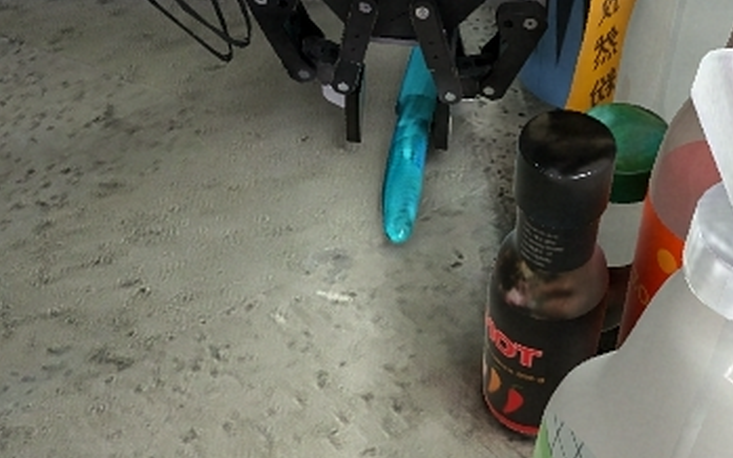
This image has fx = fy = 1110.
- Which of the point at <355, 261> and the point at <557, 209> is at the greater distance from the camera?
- the point at <355, 261>
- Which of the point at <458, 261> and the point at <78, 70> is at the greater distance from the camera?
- the point at <78, 70>
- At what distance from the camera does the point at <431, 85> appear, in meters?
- 0.612 m
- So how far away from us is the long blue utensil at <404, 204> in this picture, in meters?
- 0.551 m
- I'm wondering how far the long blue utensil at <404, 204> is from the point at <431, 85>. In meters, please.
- 0.093 m
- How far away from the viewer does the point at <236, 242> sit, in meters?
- 0.556 m
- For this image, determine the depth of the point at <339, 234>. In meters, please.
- 0.557 m
